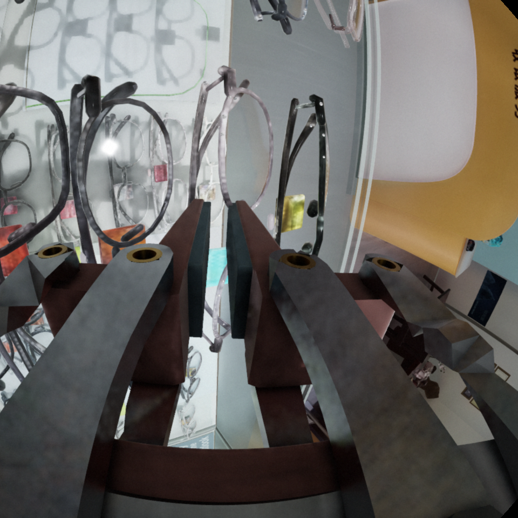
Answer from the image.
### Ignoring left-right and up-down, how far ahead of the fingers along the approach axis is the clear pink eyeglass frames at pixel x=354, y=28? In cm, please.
3.6 centimeters.

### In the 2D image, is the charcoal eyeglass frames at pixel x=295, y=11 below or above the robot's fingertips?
Above.

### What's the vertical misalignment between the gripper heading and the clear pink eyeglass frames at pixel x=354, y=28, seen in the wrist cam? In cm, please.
Up by 11.2 centimeters.

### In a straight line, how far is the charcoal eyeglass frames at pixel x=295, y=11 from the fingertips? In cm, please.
12.2 centimeters.

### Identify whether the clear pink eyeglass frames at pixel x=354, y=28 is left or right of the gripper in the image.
Right.

